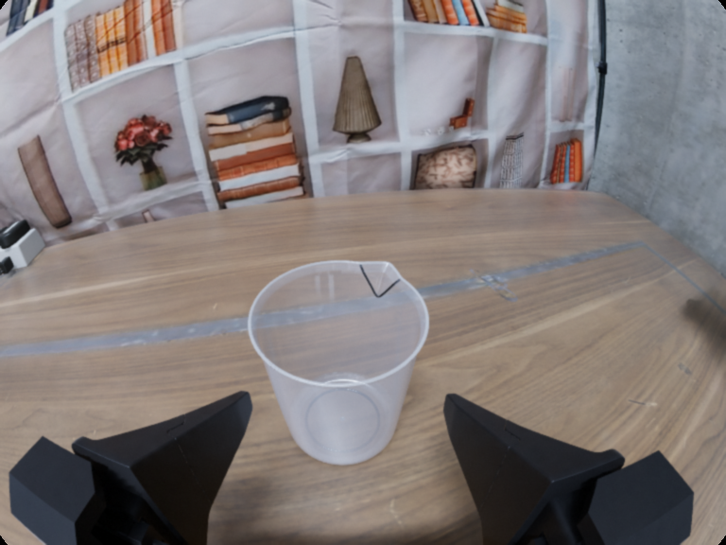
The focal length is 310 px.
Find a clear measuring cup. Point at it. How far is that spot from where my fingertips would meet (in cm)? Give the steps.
Where the fingertips would meet: at (346, 402), depth: about 12.5 cm
Clear measuring cup: at (358, 360), depth: about 19.5 cm
Ahead = object depth - fingertip depth = 19.5 - 12.5 = 7.0 cm
Right of the fingertips: about 0.4 cm
Down from the fingertips: about 0.1 cm
Total distance = sqrt(ahead^2 + right^2 + down^2) = sqrt(7.0^2 + 0.4^2 + 0.1^2) = 7.0 cm
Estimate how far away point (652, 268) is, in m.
0.35
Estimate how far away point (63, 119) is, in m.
0.26
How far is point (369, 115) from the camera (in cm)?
44.2
